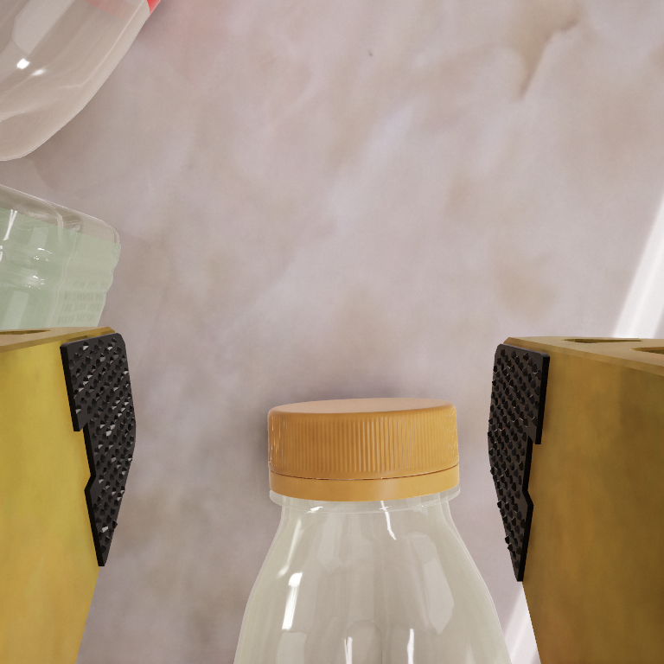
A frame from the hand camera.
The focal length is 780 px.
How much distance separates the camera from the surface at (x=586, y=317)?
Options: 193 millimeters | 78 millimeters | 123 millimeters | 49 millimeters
193 millimeters
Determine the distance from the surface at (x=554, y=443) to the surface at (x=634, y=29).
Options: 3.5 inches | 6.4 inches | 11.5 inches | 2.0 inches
6.4 inches
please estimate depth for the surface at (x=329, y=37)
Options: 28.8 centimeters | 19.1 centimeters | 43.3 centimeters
19.1 centimeters
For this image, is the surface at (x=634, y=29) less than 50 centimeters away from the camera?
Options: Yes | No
Yes
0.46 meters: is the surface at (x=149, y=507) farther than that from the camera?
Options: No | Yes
No
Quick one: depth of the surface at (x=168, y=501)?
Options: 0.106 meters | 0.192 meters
0.192 meters
